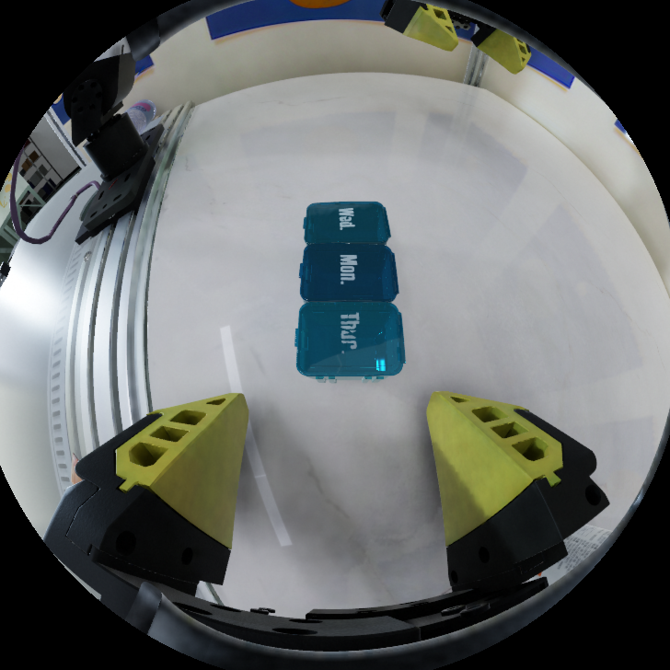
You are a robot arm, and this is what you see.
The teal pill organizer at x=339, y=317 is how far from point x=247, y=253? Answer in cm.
~8.1 cm.
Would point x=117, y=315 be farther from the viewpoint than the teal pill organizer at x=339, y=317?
Yes.
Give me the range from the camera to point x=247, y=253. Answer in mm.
~135 mm.
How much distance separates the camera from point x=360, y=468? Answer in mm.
~98 mm.
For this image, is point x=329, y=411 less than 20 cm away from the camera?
Yes.
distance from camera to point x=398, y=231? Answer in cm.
~13.9 cm.
